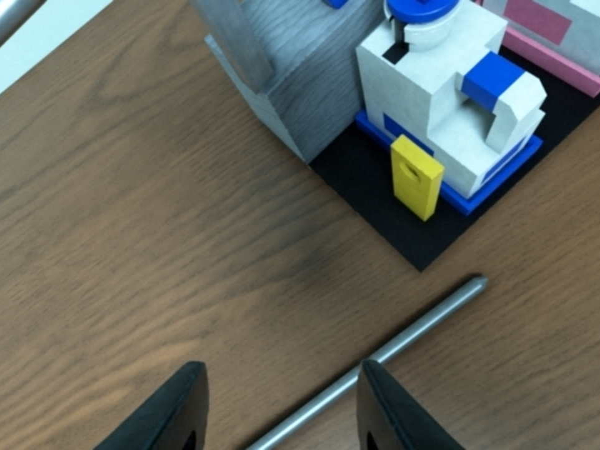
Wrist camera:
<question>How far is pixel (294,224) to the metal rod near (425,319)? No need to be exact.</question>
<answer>Approximately 11cm.</answer>
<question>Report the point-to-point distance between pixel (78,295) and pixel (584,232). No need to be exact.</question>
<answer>Approximately 35cm.</answer>
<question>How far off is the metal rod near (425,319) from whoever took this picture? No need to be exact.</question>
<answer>Approximately 22cm.</answer>
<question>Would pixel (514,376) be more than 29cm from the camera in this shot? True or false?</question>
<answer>False.</answer>
